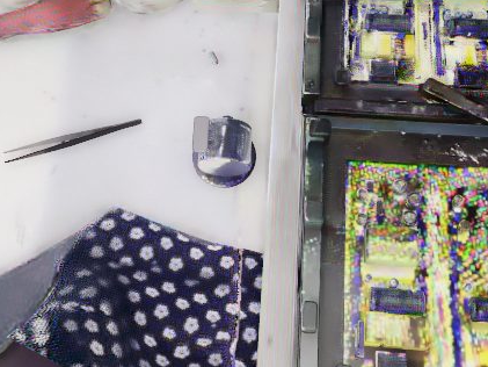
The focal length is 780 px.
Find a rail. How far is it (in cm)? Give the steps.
Position in the image: (278, 239)
Opposite edges: (271, 143), (302, 145)
Size in pixels = sqrt((302 - 271)^2 + (145 - 143)^2) = 31 px
Actual size: about 2.4 cm
Depth = focal length * actual size / size in pixels = 780 * 2.4 / 31 = 60.4 cm
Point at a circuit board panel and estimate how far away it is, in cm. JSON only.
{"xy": [409, 227], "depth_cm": 55.2}
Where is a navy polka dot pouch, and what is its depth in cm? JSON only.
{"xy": [147, 282], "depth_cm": 61.0}
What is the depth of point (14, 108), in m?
0.69
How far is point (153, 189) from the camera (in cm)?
65.2
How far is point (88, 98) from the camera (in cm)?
69.3
